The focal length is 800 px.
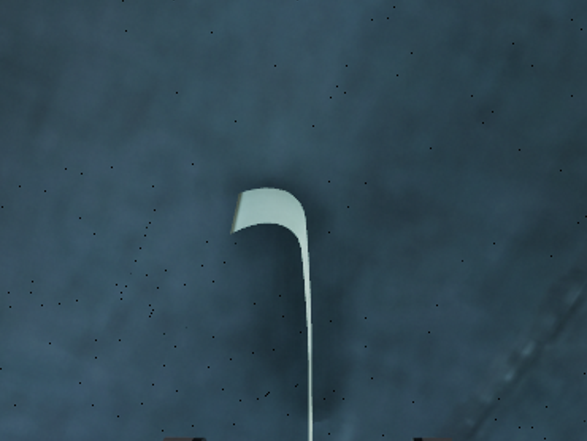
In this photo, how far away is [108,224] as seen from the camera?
19.5cm

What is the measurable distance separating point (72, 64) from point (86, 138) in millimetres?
17

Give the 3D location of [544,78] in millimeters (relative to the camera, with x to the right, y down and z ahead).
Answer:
(56, -32, 174)

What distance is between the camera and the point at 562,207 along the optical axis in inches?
7.29

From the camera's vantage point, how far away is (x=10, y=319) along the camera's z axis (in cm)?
20.6

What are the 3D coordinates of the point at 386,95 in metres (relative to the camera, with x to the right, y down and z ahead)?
(0.021, -0.028, 0.178)

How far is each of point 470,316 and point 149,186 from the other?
0.273 feet

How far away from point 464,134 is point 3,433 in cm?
14.0

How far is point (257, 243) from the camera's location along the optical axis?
194 millimetres

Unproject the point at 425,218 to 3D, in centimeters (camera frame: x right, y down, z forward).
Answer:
(3.1, -0.1, 18.9)

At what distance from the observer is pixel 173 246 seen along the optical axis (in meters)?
0.196

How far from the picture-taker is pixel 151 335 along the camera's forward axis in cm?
20.5

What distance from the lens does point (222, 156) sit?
186mm

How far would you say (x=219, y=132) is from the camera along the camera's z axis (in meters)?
0.184

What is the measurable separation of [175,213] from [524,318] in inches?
3.48

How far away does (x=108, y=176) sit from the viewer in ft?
0.624
